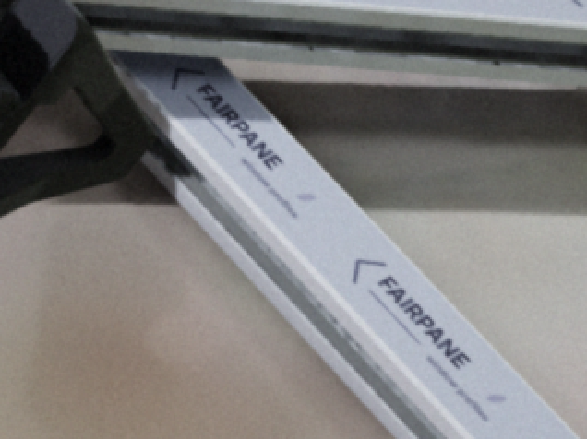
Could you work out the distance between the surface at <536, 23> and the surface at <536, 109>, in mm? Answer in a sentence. The surface at <536, 23> and the surface at <536, 109> are 78 millimeters apart.
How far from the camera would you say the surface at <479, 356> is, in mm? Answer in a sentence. The estimated depth of the surface at <479, 356> from the camera is 945 millimeters.
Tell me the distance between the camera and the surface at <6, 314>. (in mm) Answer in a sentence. The surface at <6, 314> lies at roughly 951 millimeters from the camera.
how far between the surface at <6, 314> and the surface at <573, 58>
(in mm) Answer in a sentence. Measured point to point, the surface at <6, 314> and the surface at <573, 58> are 224 millimeters apart.
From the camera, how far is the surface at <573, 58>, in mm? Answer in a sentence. The camera is separated from the surface at <573, 58> by 1015 millimeters.
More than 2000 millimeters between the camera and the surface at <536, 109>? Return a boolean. false
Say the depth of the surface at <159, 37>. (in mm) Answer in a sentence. The estimated depth of the surface at <159, 37> from the camera is 969 millimeters.
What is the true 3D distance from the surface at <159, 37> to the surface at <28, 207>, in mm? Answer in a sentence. The straight-line distance between the surface at <159, 37> and the surface at <28, 207> is 75 millimeters.
